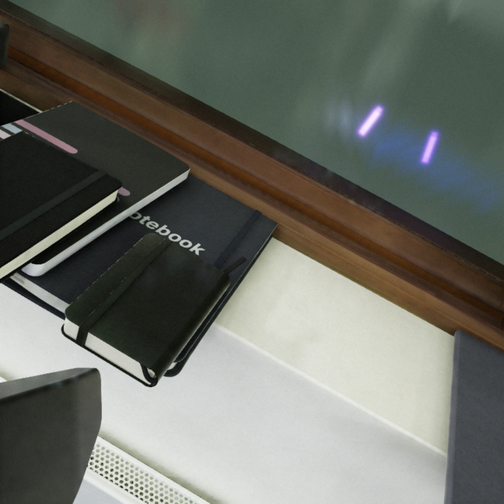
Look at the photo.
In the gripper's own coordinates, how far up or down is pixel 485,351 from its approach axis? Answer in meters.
You'd move 0.096 meters down.

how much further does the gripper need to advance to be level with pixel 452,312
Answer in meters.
Around 0.404 meters forward.

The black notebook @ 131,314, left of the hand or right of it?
I'm going with left.

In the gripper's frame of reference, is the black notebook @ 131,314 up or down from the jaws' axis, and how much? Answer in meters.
Move 0.035 meters down.

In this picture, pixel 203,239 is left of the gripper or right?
That's left.

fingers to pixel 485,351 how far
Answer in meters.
Estimated at 0.437 meters.

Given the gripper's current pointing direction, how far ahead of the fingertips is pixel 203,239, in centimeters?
That'd be 36.0 centimeters.

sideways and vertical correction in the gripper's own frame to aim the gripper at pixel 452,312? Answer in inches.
Move 6.6 inches to the right and 2.6 inches down.

